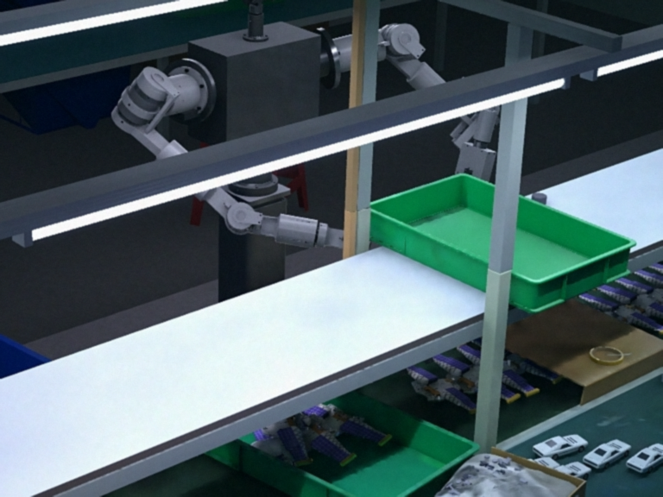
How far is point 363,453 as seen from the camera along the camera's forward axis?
3.736 m

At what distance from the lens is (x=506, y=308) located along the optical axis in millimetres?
3597

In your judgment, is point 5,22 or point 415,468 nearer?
point 5,22

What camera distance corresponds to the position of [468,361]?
4199mm

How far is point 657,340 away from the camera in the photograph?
4188 mm

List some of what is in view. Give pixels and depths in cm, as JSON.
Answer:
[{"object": "yellowish tape roll", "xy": [610, 364], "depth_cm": 405.2}, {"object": "white toy car", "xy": [609, 454], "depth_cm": 372.0}]

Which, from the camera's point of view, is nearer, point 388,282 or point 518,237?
point 388,282

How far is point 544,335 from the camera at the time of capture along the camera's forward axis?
13.771ft

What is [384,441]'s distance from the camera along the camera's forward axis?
146.86 inches

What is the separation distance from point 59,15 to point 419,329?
100.5 cm

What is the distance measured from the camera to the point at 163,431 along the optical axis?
309.0 cm

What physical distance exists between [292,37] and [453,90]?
1.428 metres

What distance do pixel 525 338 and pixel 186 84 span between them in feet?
3.514

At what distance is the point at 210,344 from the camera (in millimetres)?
3423

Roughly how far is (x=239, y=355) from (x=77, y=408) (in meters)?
0.386

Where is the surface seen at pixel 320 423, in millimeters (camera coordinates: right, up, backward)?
(-25, -404, -3785)

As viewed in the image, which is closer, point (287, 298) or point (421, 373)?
point (287, 298)

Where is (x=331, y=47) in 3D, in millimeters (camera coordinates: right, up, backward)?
(1, 536, -4377)
